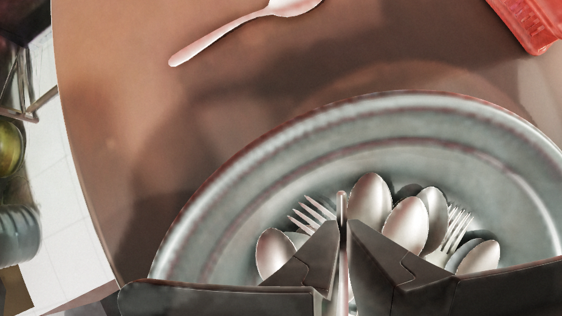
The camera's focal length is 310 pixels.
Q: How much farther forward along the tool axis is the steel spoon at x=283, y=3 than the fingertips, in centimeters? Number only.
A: 19.4
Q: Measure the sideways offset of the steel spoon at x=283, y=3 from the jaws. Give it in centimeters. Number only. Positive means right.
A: -3.7
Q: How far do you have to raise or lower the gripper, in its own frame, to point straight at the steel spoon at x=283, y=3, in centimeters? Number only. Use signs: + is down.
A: -12.2
